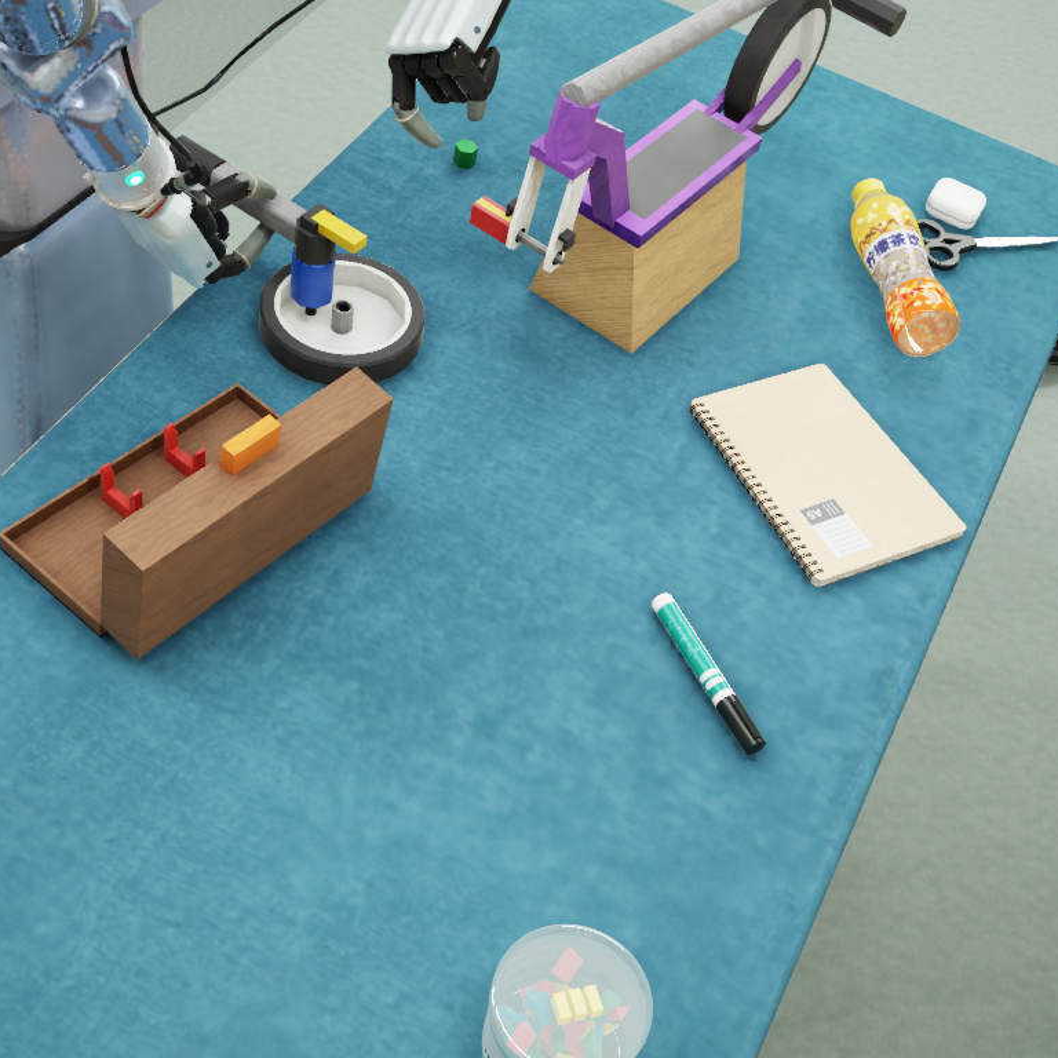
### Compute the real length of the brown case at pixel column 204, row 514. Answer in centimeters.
28

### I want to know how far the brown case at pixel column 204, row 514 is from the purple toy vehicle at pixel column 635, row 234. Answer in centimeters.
47

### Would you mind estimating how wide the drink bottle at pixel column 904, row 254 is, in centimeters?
5

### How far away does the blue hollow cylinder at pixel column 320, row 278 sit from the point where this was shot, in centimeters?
135

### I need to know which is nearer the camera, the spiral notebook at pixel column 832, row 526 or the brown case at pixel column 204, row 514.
brown case

